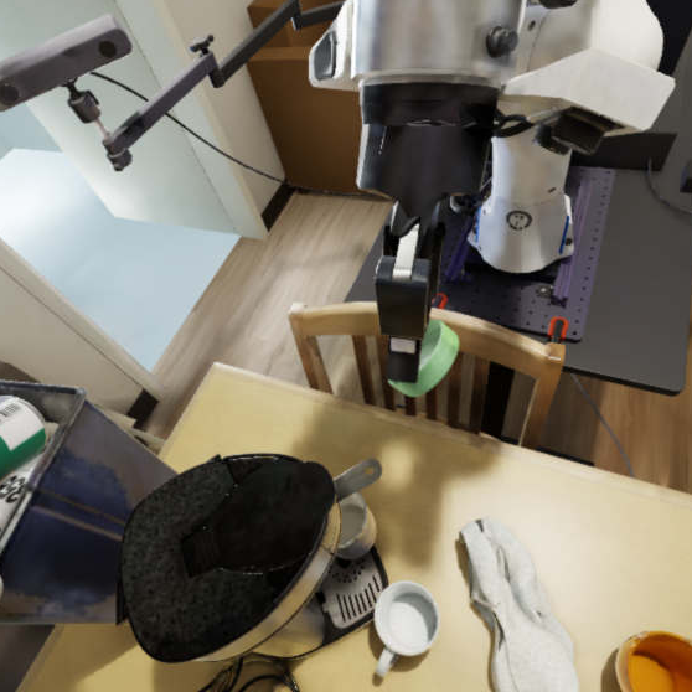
* **depth to the coffee maker located at [268, 568]:** 393 millimeters
* **depth of pixel [683, 278]:** 810 millimeters
* **true distance the coffee maker located at [268, 568] to the orange mug located at [690, 681]:** 487 millimeters
* **the white towel located at [528, 646] to the white mug located at [409, 619] straight line:** 151 millimeters
* **pixel [191, 15] to the white towel located at [528, 646] depth separation:** 1078 millimeters
* **the orange mug located at [690, 681] range from camera:** 500 millimeters
* **pixel [452, 612] observed depth:** 609 millimeters
* **range to the white mug located at [409, 619]:** 609 millimeters
